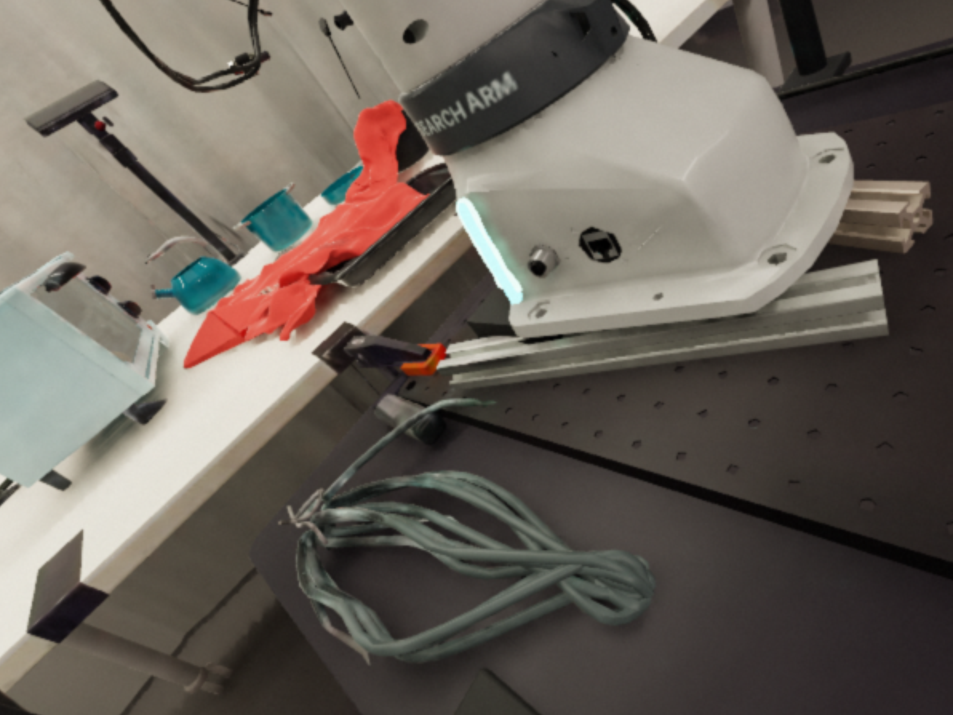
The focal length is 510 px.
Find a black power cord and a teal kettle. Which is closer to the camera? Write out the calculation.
Black power cord: at (0, 495), depth ≈ 75.8 cm
Teal kettle: at (200, 280), depth ≈ 98.1 cm
Compare the depths: 75.8 < 98.1
Answer: black power cord
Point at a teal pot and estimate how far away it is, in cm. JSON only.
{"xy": [272, 224], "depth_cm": 100.0}
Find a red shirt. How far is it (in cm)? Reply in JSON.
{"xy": [354, 229], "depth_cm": 71.9}
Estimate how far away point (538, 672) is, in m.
0.215
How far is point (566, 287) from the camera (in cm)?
30.0
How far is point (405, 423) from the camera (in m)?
0.360
